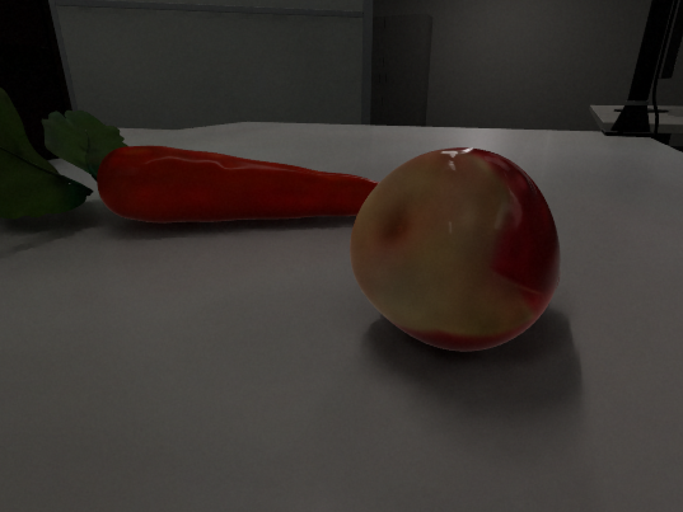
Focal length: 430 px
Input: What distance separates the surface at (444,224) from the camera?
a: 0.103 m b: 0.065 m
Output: a
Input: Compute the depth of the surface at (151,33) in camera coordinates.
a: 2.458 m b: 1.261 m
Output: b
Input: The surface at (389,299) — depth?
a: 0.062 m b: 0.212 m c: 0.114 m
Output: c
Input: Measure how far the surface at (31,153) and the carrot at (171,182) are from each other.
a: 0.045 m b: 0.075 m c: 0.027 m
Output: b
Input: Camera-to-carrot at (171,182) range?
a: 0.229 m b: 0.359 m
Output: a
